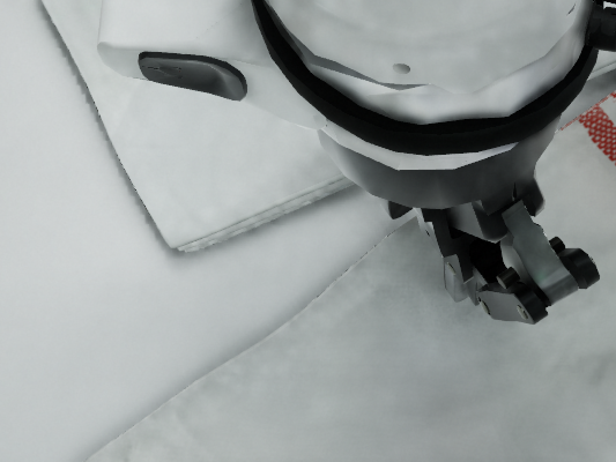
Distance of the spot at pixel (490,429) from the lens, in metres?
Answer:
0.880 m.
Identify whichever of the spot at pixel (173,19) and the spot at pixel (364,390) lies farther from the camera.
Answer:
The spot at pixel (364,390).
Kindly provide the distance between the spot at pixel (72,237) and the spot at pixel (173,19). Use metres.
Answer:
0.229 m.
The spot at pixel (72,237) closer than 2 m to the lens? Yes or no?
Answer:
Yes.
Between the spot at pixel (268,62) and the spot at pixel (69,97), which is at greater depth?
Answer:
The spot at pixel (69,97).
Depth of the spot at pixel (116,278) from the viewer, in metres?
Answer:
0.912 m.
